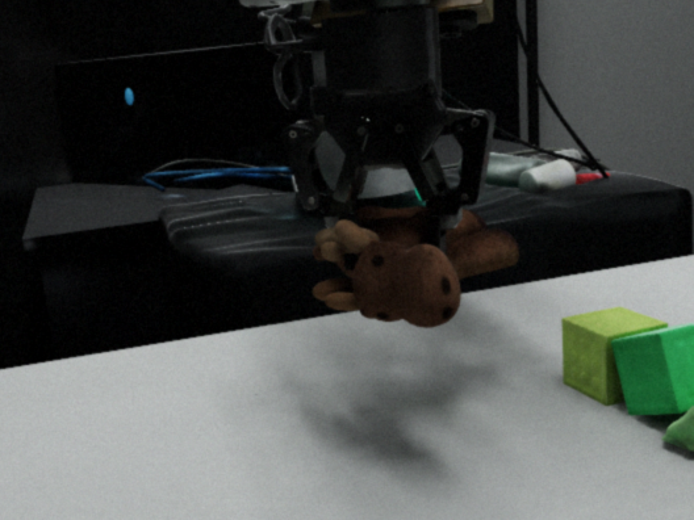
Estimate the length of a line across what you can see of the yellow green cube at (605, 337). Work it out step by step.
Actual size ≈ 7.6 cm
Edge pixels: (578, 391), (622, 307)
Size in the image = √((622 - 578)² + (391 - 307)²) = 95 px
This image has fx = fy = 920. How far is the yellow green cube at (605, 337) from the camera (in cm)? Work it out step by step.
Depth = focal length · actual size / size in the image = 920 · 7.6 / 95 = 73.6 cm
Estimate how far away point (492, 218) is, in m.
1.082
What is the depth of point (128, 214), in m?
1.877
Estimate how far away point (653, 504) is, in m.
0.536
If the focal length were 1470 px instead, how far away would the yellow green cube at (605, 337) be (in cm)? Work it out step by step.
Depth = focal length · actual size / size in the image = 1470 · 7.6 / 95 = 117.6 cm
